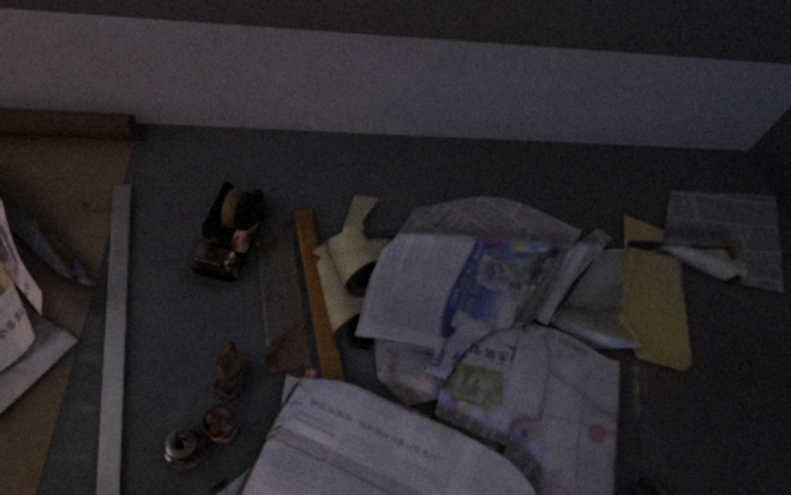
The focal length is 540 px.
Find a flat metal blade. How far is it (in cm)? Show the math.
Location: (283, 357)
Opposite edges: (262, 305), (301, 300)
Size in the image = √((301 - 262)² + (305 - 300)²) = 39 px
Actual size ≈ 5.5 cm
Depth = focal length · actual size / size in the image = 540 · 5.5 / 39 = 76.2 cm
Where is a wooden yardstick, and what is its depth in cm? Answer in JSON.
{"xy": [323, 332], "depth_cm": 73.4}
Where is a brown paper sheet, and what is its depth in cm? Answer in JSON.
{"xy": [64, 171], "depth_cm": 83.6}
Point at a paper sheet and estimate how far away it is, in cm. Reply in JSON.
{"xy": [724, 241], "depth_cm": 92.0}
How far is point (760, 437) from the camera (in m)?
0.741
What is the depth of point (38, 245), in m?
0.752
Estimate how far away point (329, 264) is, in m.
0.789
